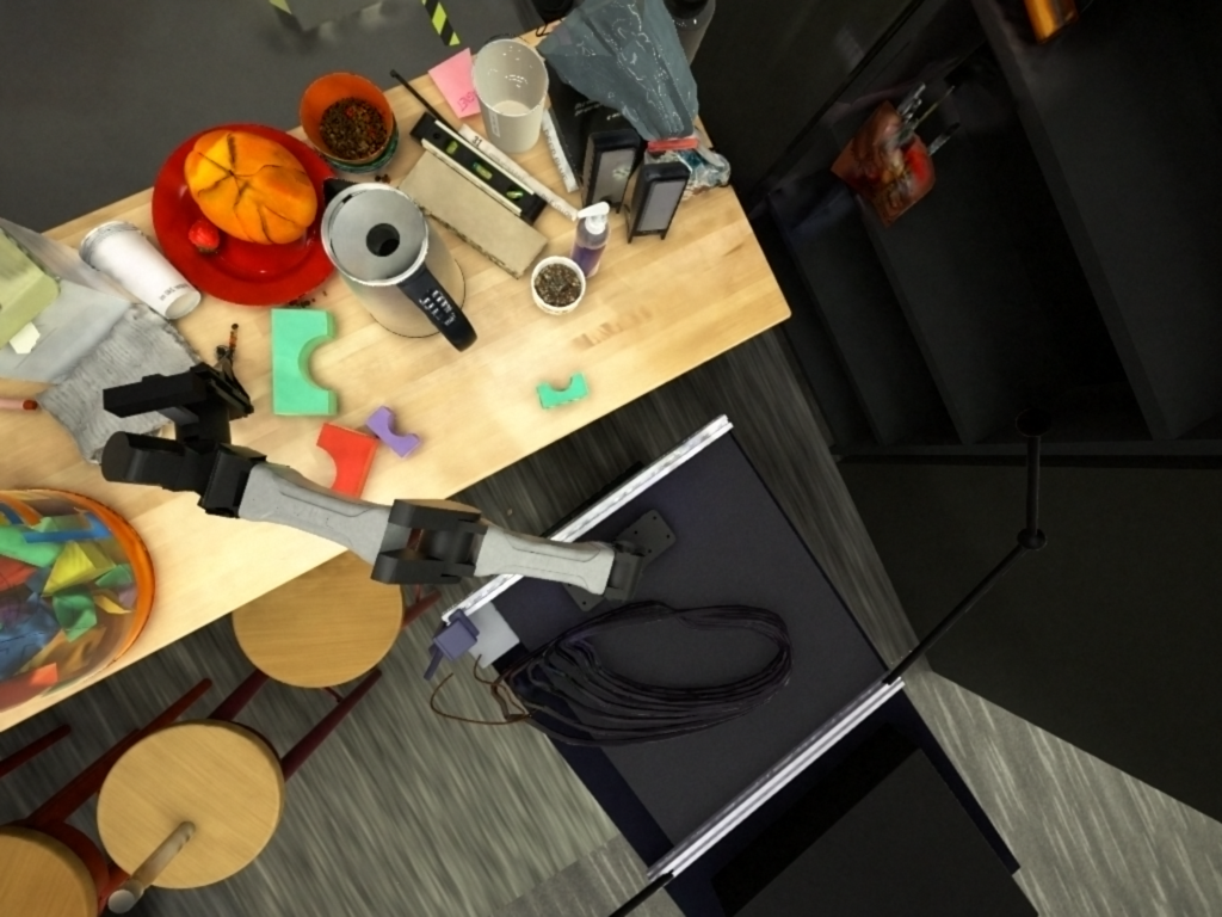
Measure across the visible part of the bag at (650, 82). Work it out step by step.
Real size ~ 28.9 cm
Opposite edges: (578, 6), (729, 164)
Size in the image = sqrt((729 - 578)**2 + (164 - 6)**2) = 219 px
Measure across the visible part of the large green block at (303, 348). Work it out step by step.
Real size ~ 15.3 cm
Opposite edges: (303, 309), (304, 415)
Size in the image = sqrt((304 - 303)**2 + (415 - 309)**2) = 106 px
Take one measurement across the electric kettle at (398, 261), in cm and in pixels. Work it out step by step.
Real size ~ 12.8 cm
Opposite edges: (355, 294), (437, 232)
Size in the image = sqrt((437 - 355)**2 + (294 - 232)**2) = 103 px
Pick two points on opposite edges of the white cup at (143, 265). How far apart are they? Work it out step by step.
Real size ~ 6.6 cm
Opposite edges: (127, 290), (155, 249)
Size in the image = sqrt((155 - 127)**2 + (290 - 249)**2) = 50 px
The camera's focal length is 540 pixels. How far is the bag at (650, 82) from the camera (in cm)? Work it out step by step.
Depth = focal length * real size / size in the image = 540 * 28.9 / 219 = 71.3 cm
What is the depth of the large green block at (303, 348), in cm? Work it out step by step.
Depth = focal length * real size / size in the image = 540 * 15.3 / 106 = 77.9 cm
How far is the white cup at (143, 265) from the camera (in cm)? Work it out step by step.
Depth = focal length * real size / size in the image = 540 * 6.6 / 50 = 71.3 cm
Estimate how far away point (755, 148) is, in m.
1.574
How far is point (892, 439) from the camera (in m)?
1.689
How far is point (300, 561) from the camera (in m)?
0.815
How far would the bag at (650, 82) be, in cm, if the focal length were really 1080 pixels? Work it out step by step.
Depth = focal length * real size / size in the image = 1080 * 28.9 / 219 = 142.5 cm
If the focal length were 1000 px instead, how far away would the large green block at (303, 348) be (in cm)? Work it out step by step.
Depth = focal length * real size / size in the image = 1000 * 15.3 / 106 = 144.3 cm
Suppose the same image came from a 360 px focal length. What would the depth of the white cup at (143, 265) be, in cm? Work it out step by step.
Depth = focal length * real size / size in the image = 360 * 6.6 / 50 = 47.5 cm
